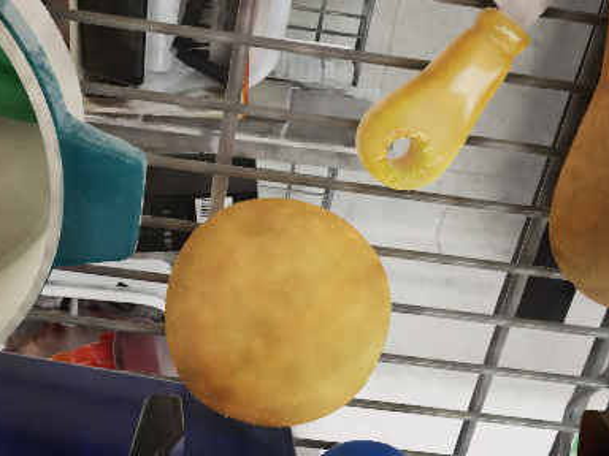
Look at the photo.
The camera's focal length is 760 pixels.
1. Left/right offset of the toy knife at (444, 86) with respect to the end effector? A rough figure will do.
right 1 in
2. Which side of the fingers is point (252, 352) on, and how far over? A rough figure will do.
left 1 in
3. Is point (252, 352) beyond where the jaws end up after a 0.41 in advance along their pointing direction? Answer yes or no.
yes
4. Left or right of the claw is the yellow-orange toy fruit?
left
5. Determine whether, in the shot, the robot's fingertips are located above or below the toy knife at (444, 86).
below
